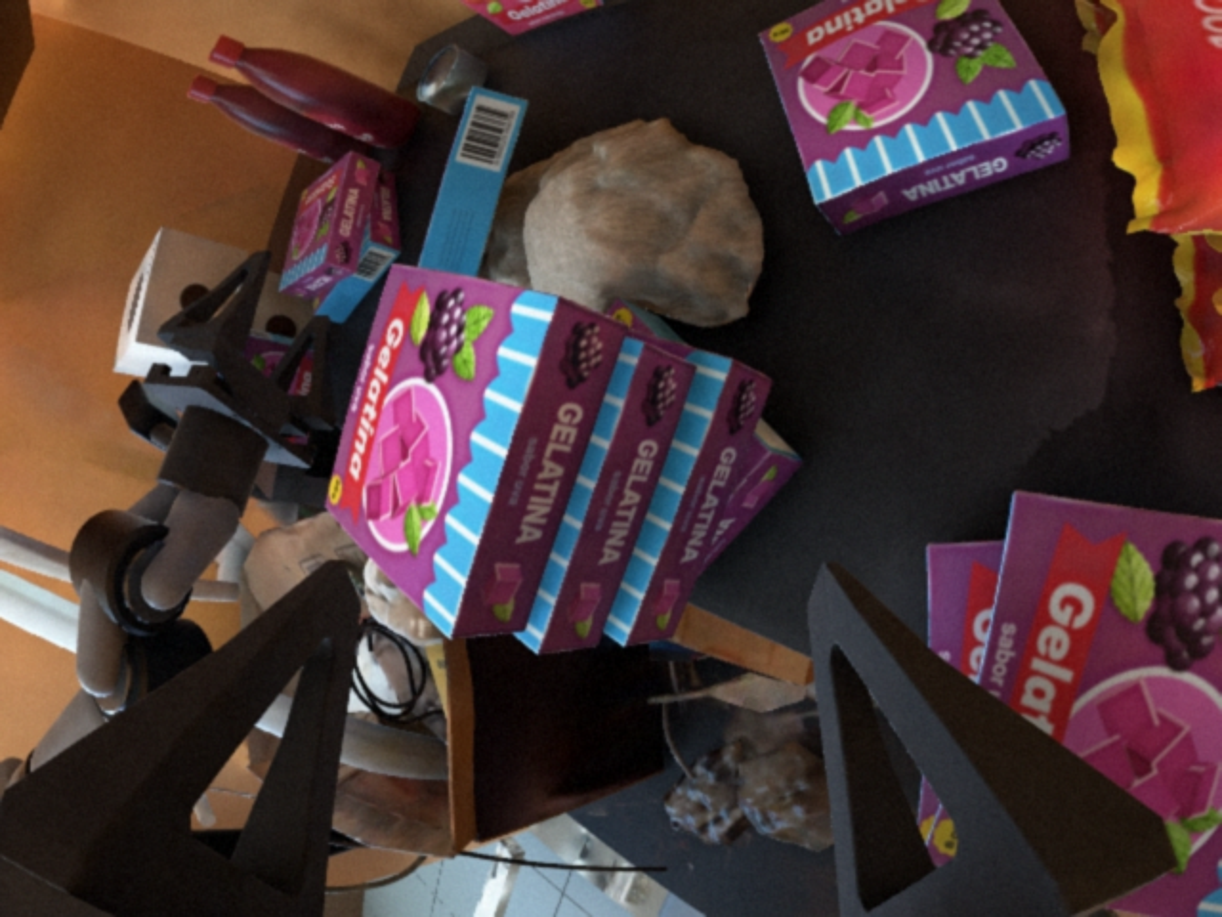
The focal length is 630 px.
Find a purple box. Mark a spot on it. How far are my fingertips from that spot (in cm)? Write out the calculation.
Where the fingertips would meet: at (579, 587), depth ≈ 11.4 cm
Purple box: at (669, 558), depth ≈ 17.8 cm
Ahead = object depth - fingertip depth = 17.8 - 11.4 = 6.4 cm
Right of the fingertips ≈ 2.2 cm
Down from the fingertips ≈ 0.5 cm
Straight-line distance = √(ahead² + right² + down²) = √(6.4² + 2.2² + 0.5²) = 6.8 cm
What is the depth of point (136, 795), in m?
0.05
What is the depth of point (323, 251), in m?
0.37
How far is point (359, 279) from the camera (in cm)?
41.3
